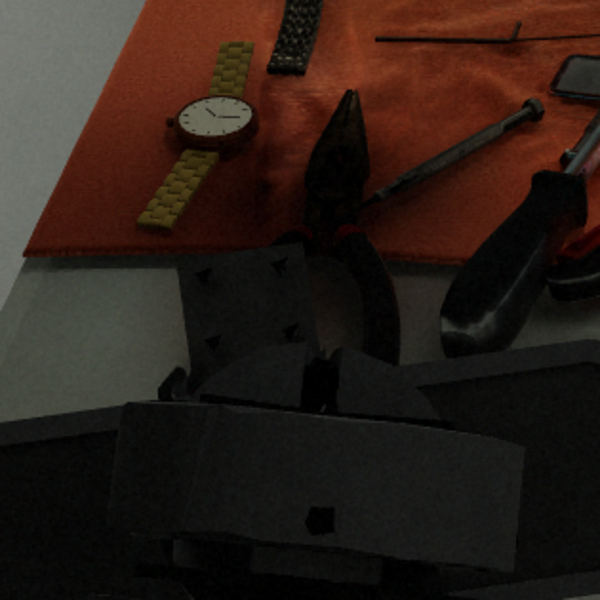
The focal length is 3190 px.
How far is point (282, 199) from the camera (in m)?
0.98
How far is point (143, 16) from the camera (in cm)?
108.1
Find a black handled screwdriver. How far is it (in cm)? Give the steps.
Pixel: (480, 301)
Edge pixels: (531, 177), (588, 215)
Span in pixels = sqrt((588 - 531)^2 + (215 - 177)^2) = 69 px
True span: about 2.0 cm
Distance = focal length * true span / span in pixels = 3190 * 2.0 / 69 = 92.5 cm
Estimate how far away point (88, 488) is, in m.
0.58
